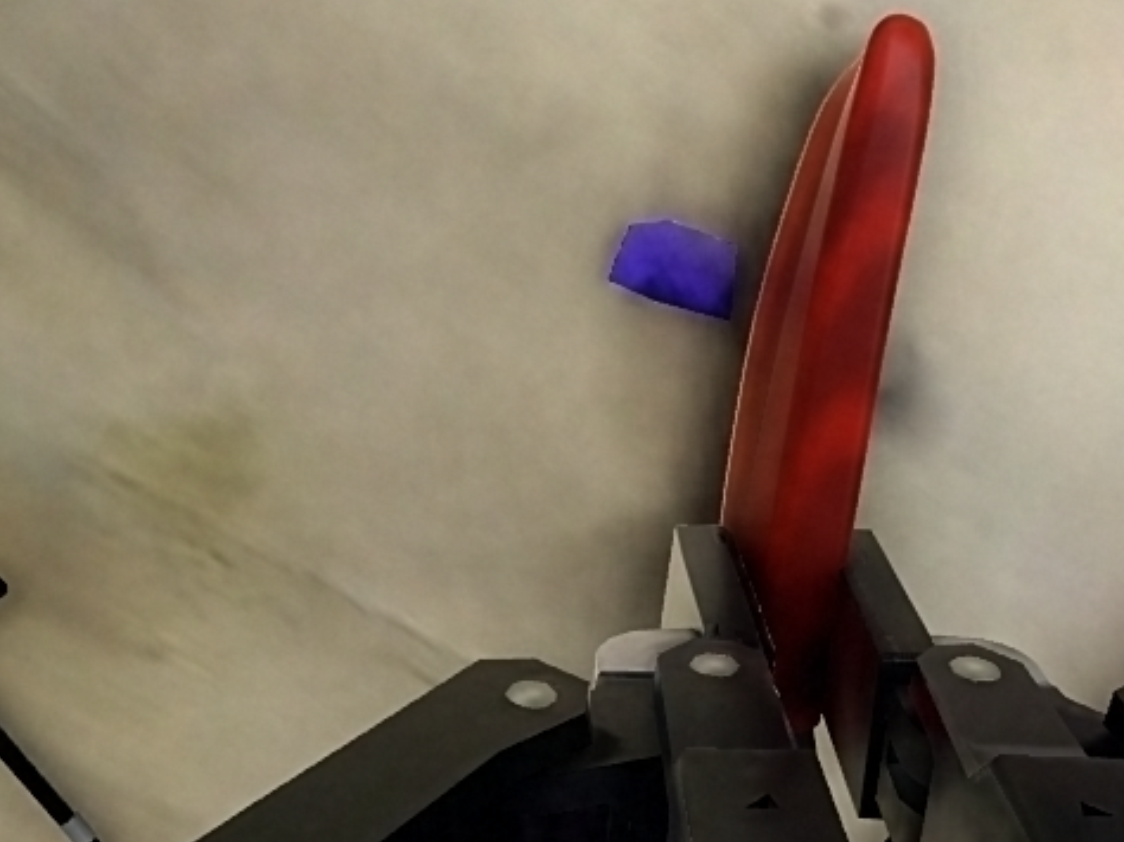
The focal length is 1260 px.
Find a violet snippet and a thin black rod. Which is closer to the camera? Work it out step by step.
Violet snippet: pixel (677, 264), depth ~ 15.9 cm
Thin black rod: pixel (86, 833), depth ~ 19.3 cm
Compare the depths: 15.9 < 19.3
Answer: violet snippet
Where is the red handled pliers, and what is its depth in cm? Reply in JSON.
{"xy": [892, 81], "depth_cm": 13.3}
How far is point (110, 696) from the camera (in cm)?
18.6
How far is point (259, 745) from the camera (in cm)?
19.0
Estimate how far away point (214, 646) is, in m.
0.183
